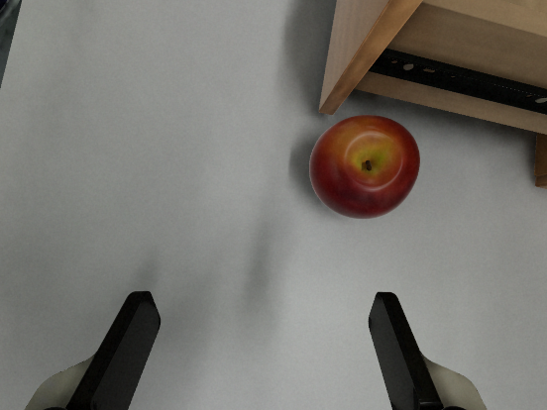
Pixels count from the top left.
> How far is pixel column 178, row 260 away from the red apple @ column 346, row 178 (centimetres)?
From pixel column 178, row 260 to the red apple @ column 346, row 178 it is 15.6 centimetres.
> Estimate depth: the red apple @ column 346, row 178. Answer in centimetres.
The red apple @ column 346, row 178 appears at a camera distance of 18.1 centimetres.
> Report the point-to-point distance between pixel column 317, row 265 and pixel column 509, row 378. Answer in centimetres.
The distance from pixel column 317, row 265 to pixel column 509, row 378 is 21.8 centimetres.
